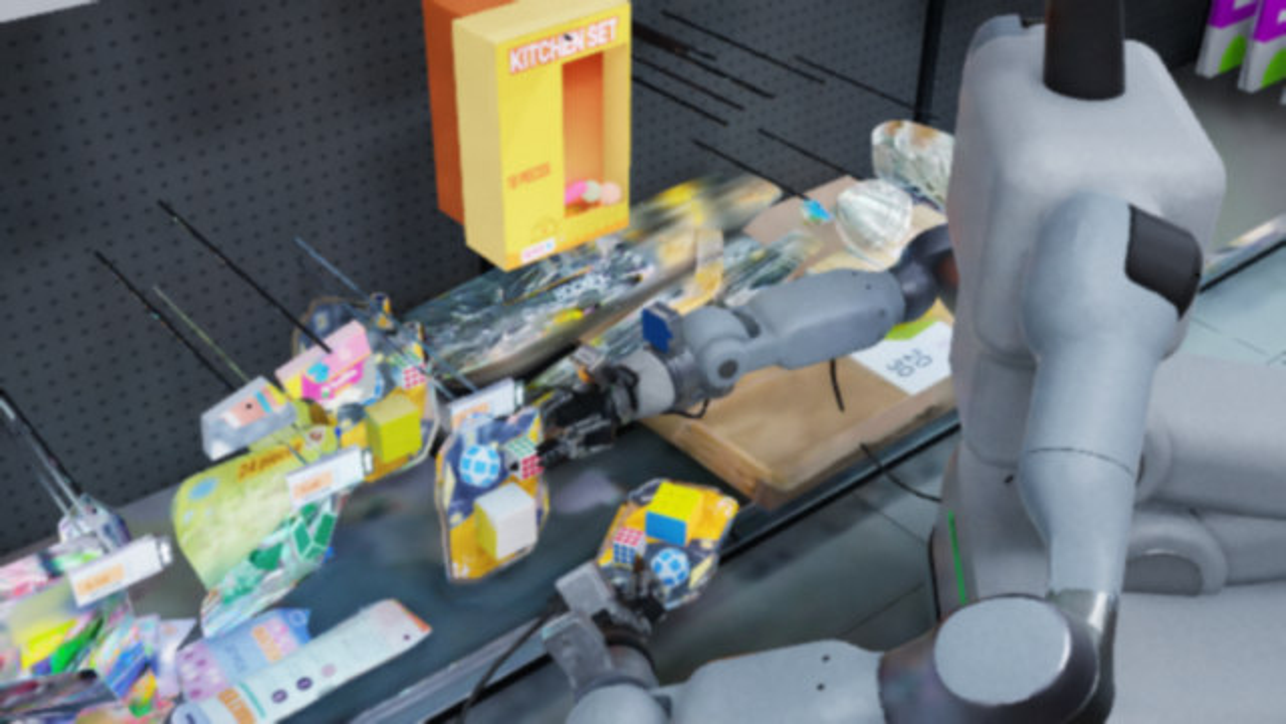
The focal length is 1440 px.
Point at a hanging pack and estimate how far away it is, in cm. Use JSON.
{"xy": [314, 381], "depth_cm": 140.4}
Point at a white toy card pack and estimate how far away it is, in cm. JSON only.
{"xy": [372, 640], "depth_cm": 158.0}
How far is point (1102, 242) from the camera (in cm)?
112.8
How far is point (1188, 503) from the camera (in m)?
1.482
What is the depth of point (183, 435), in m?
1.813
